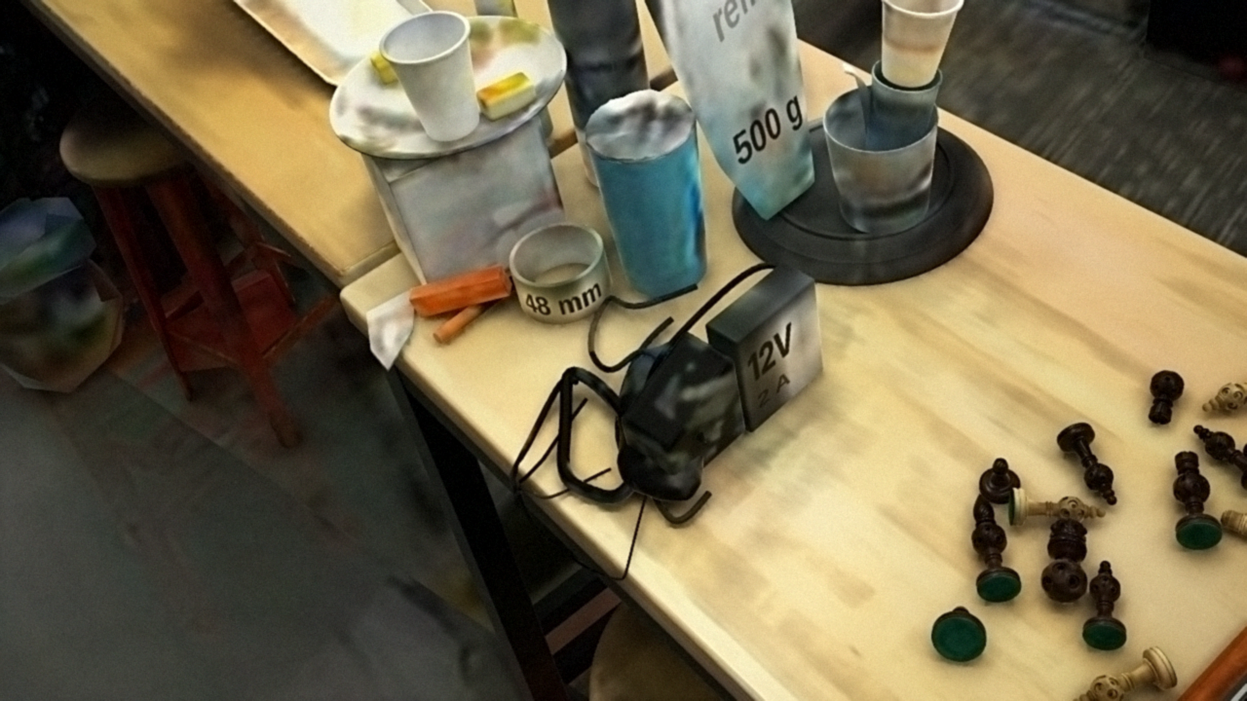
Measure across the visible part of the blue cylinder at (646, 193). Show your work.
Physical size ≈ 8.9 cm
Edge pixels: (605, 206), (700, 178)
Size in pixels = √((700 − 605)² + (206 − 178)²) = 99 px
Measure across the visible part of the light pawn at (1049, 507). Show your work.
Physical size ≈ 6.2 cm
Edge pixels: (1008, 507), (1094, 507)
Size in pixels = 1094 − 1008 = 86 px
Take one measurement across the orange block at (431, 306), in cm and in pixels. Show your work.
Physical size ≈ 14.5 cm
Edge pixels: (370, 346), (498, 265)
Size in pixels = √((498 − 370)² + (346 − 265)²) = 151 px
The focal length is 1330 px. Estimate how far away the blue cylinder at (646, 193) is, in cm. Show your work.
Depth = focal length × physical size ÷ size in pixels = 1330 × 8.9 ÷ 99 = 119.6 cm
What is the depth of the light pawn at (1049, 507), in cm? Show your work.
Depth = focal length × physical size ÷ size in pixels = 1330 × 6.2 ÷ 86 = 95.9 cm
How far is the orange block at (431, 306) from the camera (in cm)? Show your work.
Depth = focal length × physical size ÷ size in pixels = 1330 × 14.5 ÷ 151 = 127.7 cm
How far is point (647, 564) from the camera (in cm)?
105.0
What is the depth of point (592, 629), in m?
1.905
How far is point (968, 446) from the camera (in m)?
1.075
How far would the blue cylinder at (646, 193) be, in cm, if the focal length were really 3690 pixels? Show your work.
Depth = focal length × physical size ÷ size in pixels = 3690 × 8.9 ÷ 99 = 331.7 cm
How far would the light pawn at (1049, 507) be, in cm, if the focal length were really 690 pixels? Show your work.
Depth = focal length × physical size ÷ size in pixels = 690 × 6.2 ÷ 86 = 49.7 cm
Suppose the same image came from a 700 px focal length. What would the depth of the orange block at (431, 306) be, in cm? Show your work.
Depth = focal length × physical size ÷ size in pixels = 700 × 14.5 ÷ 151 = 67.2 cm
